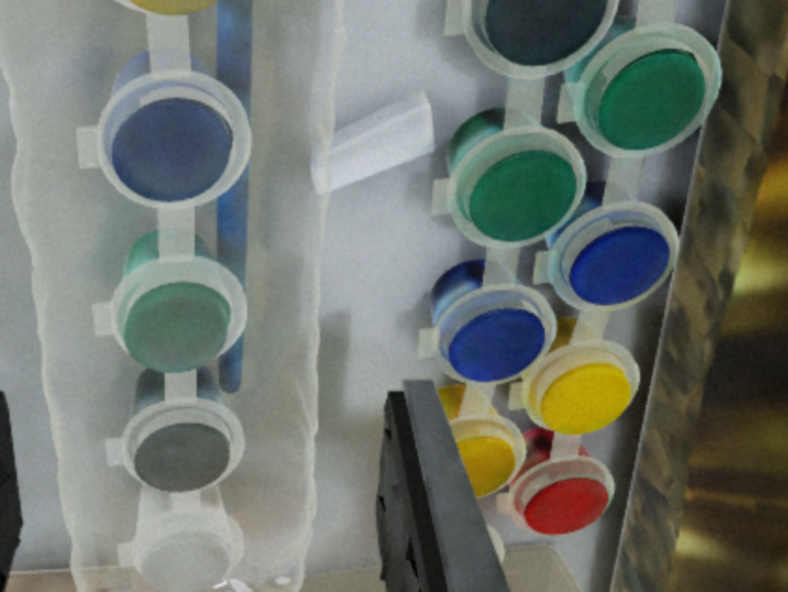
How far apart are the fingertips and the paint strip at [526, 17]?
7.2 cm

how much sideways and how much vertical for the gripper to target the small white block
right 3.1 cm and up 3.7 cm

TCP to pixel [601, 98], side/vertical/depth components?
right 5.5 cm, up 4.3 cm and forward 2.4 cm

